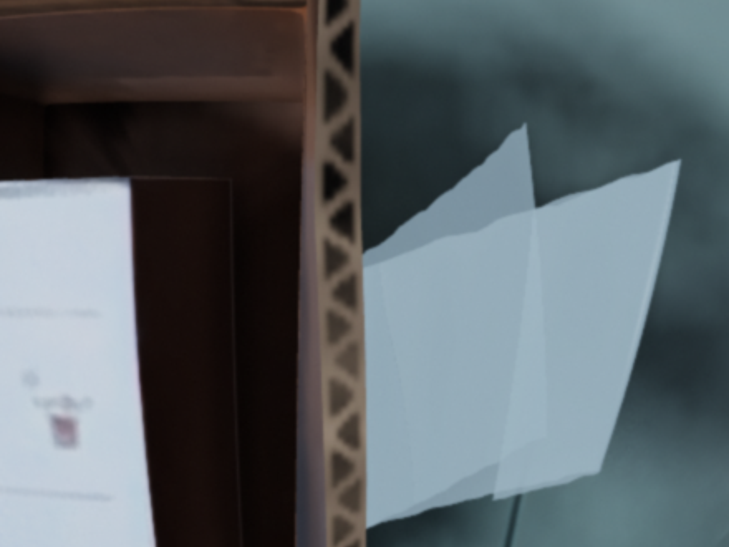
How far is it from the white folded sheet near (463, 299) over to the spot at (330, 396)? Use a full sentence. The white folded sheet near (463, 299) and the spot at (330, 396) are 7.5 inches apart.
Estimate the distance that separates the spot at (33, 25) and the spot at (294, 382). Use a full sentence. The segment joining the spot at (33, 25) and the spot at (294, 382) has a length of 6.7 inches.
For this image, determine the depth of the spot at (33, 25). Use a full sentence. The depth of the spot at (33, 25) is 4.2 inches.
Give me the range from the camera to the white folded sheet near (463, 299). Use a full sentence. The distance between the lens and the white folded sheet near (463, 299) is 9.4 inches.
